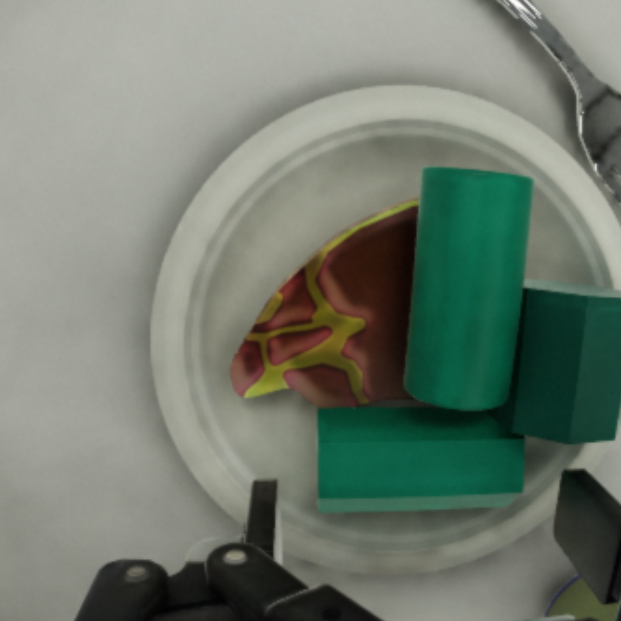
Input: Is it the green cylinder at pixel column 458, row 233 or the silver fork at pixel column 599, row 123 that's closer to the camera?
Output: green cylinder
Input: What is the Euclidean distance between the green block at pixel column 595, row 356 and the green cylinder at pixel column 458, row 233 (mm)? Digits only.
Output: 49
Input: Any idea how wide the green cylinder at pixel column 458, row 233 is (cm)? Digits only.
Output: 2.8
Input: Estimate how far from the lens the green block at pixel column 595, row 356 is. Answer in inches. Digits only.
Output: 6.0
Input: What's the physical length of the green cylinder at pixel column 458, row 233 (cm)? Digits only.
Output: 6.0
